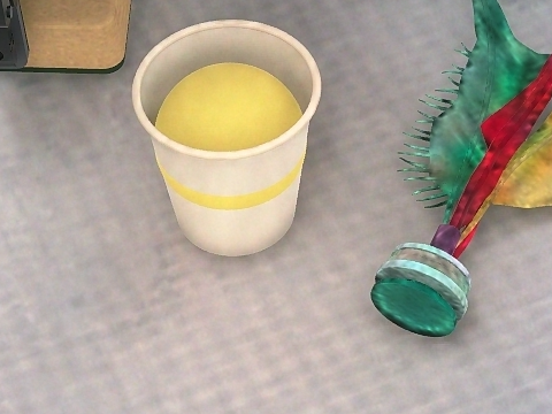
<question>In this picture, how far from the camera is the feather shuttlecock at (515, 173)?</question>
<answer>79.5 cm</answer>
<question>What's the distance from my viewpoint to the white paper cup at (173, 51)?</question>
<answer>76.7 cm</answer>
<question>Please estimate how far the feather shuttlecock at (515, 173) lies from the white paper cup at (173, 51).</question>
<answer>14.9 cm</answer>
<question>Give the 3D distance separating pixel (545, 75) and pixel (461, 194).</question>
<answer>6.6 cm</answer>
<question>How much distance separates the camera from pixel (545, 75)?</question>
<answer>79.8 cm</answer>
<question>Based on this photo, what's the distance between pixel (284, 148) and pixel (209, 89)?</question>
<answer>3.8 cm</answer>
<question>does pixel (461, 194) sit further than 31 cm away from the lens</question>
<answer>yes</answer>
